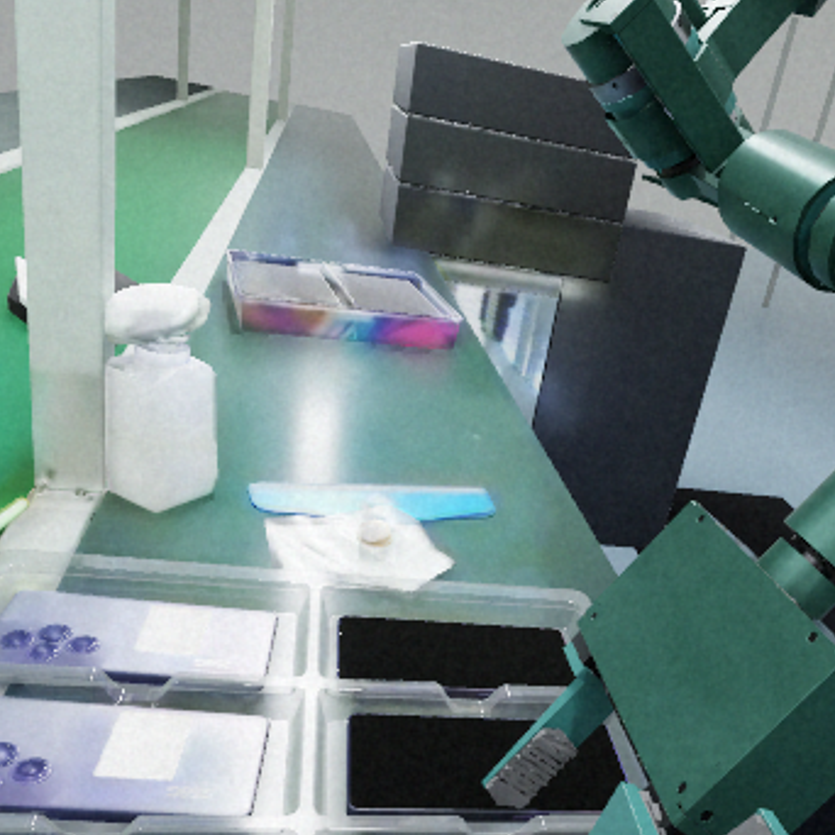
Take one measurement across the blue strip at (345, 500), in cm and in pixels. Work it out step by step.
True size ≈ 22.7 cm
Endpoints: (249, 499), (493, 502)
Size in pixels = √((493 - 249)² + (502 - 499)²) = 244 px
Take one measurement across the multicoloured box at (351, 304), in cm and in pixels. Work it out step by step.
True size ≈ 33.7 cm
Endpoints: (229, 289), (461, 318)
Size in pixels = √((461 - 229)² + (318 - 289)²) = 234 px
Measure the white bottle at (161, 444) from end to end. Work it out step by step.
True size ≈ 13.7 cm
Endpoints: (158, 339), (163, 509)
Size in pixels = √((163 - 158)² + (509 - 339)²) = 170 px
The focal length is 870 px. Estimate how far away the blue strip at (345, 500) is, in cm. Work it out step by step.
Distance = focal length · true size / size in pixels = 870 · 22.7 / 244 = 80.9 cm
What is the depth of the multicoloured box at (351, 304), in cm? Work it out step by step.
Distance = focal length · true size / size in pixels = 870 · 33.7 / 234 = 125.3 cm
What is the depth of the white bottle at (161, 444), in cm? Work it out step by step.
Distance = focal length · true size / size in pixels = 870 · 13.7 / 170 = 70.1 cm
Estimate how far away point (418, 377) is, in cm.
117.3
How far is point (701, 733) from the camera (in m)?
0.33
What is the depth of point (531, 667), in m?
0.60
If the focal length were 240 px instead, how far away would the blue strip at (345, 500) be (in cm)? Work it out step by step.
Distance = focal length · true size / size in pixels = 240 · 22.7 / 244 = 22.3 cm
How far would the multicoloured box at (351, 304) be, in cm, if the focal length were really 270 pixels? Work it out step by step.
Distance = focal length · true size / size in pixels = 270 · 33.7 / 234 = 38.9 cm
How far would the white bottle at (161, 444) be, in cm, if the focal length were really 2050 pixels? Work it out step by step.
Distance = focal length · true size / size in pixels = 2050 · 13.7 / 170 = 165.2 cm
